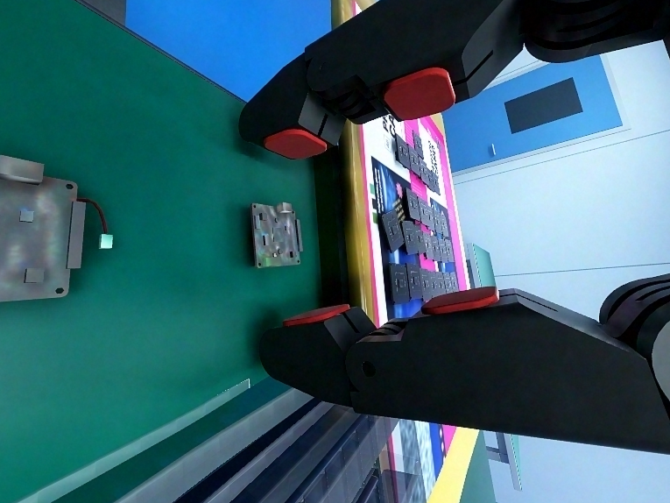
The distance from the camera to the sensor board at column 396, row 294 is 249 millimetres.
The segment joining the sensor board at column 396, row 294 and the point at column 477, row 277 has a length of 1426 millimetres.
The point at column 62, row 270 has a depth from the camera of 81 millimetres.
